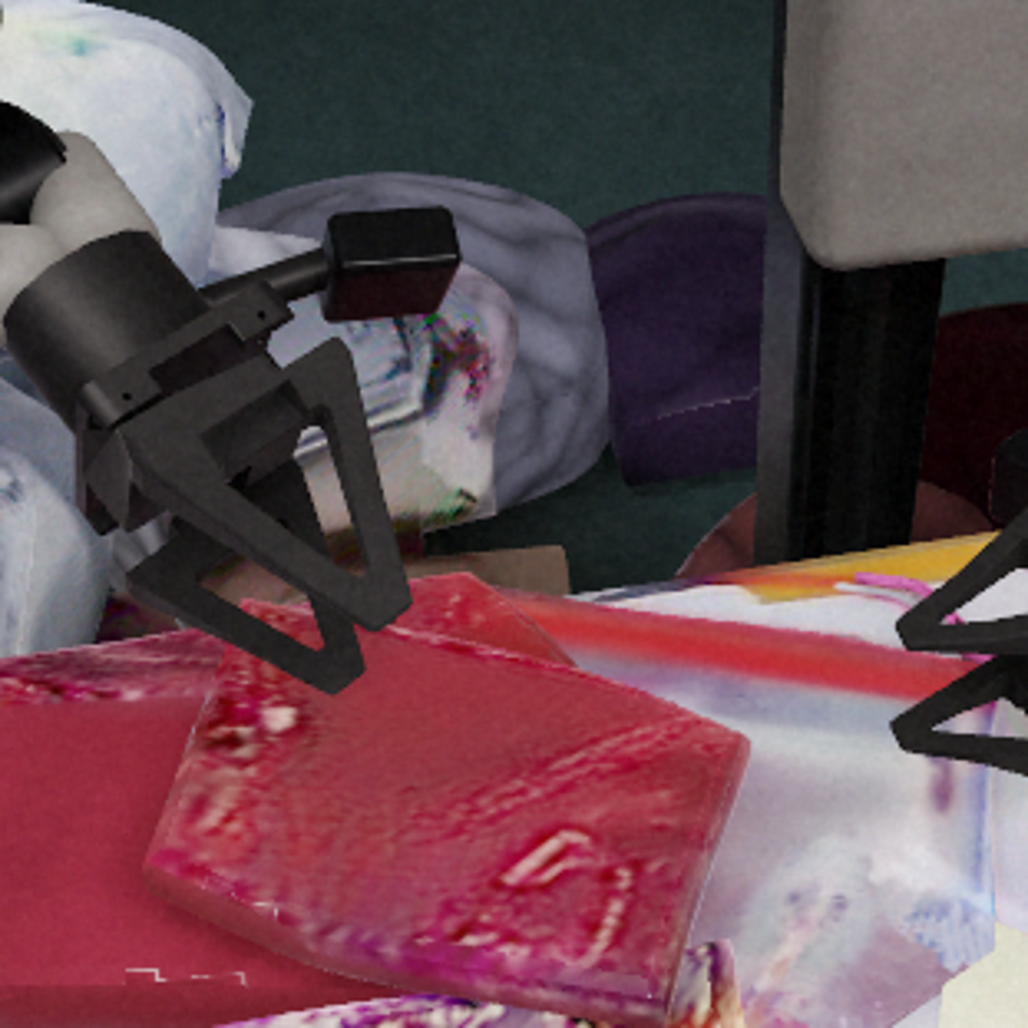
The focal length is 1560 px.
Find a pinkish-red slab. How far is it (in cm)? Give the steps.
Position in the image: (322, 831)
Opposite edges: (188, 736), (703, 898)
Size in the image = √((703 − 188)² + (898 − 736)²) = 540 px
True size ≈ 20.2 cm
Distance from the camera = focal length × true size / size in the image = 1560 × 20.2 / 540 = 58.4 cm
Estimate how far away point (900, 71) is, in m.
0.80
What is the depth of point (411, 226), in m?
0.51
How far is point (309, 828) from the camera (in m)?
0.56
